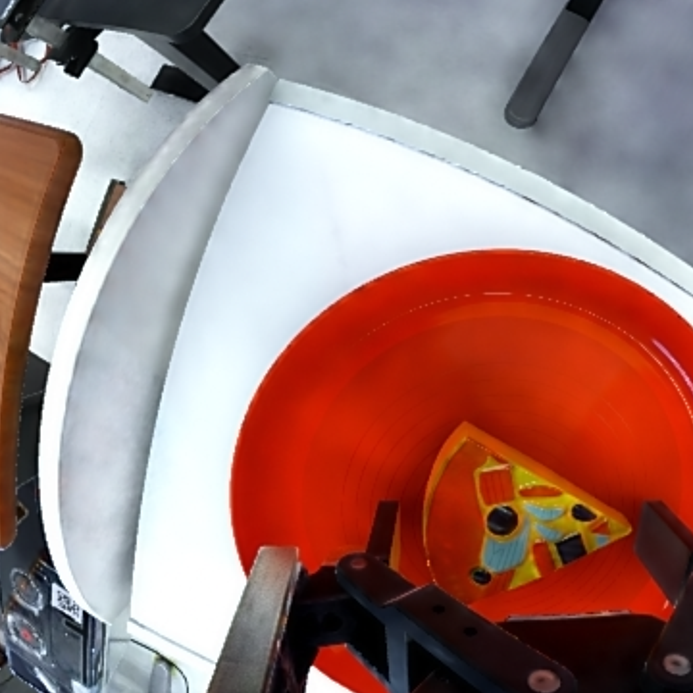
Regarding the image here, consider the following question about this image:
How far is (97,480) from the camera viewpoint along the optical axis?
154mm

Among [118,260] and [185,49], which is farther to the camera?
[185,49]

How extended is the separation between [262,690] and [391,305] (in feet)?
0.363

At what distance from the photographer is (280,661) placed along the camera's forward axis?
0.237 feet

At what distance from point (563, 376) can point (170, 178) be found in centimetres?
13.7

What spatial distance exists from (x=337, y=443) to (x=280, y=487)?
0.028m

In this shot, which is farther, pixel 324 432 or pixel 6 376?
pixel 6 376

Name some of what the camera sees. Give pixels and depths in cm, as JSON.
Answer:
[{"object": "toy pizza slice", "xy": [524, 528], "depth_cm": 13.0}]

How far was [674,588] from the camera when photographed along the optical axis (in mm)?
101

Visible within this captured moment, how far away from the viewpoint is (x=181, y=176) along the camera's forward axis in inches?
5.31

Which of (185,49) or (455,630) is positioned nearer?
(455,630)

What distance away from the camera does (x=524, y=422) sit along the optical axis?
145mm

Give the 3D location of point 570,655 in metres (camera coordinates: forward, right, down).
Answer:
(0.068, 0.041, 0.058)

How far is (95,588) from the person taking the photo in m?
0.170

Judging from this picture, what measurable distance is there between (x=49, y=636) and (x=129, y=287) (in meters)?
1.307

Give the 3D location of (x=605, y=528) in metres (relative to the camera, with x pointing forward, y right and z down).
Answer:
(0.127, 0.083, 0.057)

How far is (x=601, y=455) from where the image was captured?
5.54 inches

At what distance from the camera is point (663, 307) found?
0.373 feet
